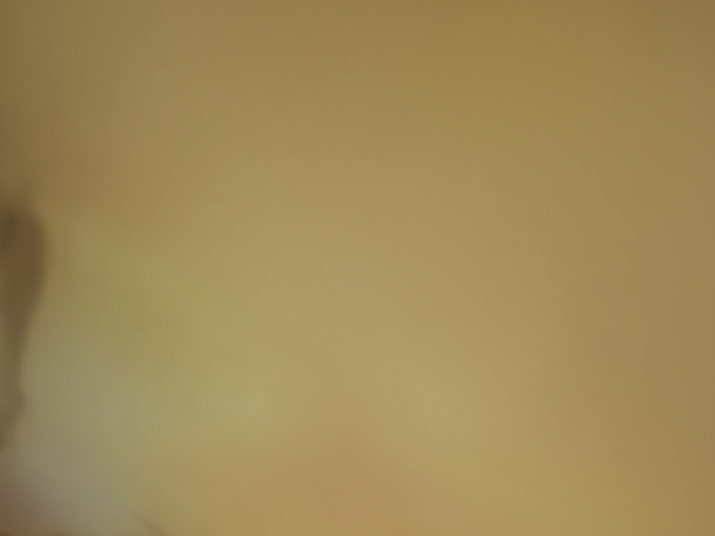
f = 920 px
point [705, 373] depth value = 360 mm
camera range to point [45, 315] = 465 mm
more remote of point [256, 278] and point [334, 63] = Point [256, 278]
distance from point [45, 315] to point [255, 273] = 128 mm
